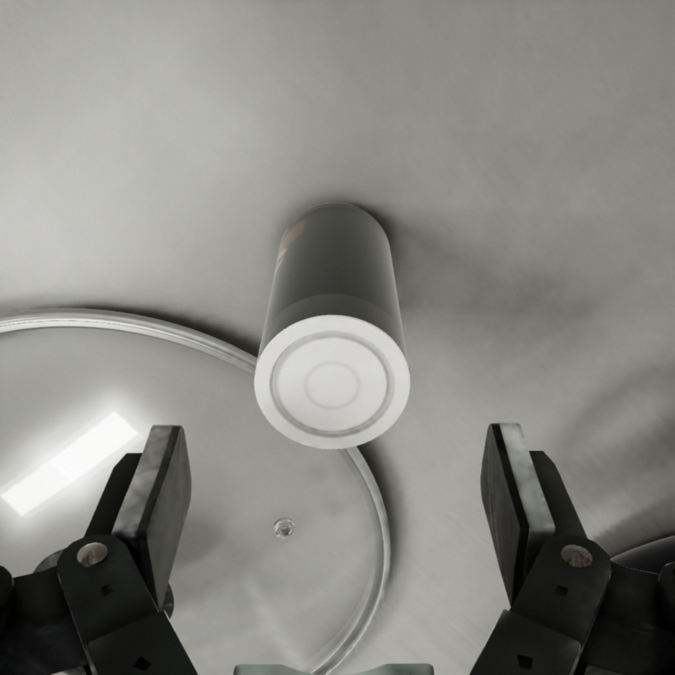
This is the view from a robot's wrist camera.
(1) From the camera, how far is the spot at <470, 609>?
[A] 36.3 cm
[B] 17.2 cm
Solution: A
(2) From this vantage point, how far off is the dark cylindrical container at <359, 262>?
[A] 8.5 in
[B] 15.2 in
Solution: A
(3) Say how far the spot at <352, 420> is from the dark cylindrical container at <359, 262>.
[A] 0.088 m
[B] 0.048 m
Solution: B
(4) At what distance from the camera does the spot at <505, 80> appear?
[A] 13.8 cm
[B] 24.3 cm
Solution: B
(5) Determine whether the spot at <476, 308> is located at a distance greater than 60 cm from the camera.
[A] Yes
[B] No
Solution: B
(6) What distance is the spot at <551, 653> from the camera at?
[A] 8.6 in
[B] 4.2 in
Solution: B
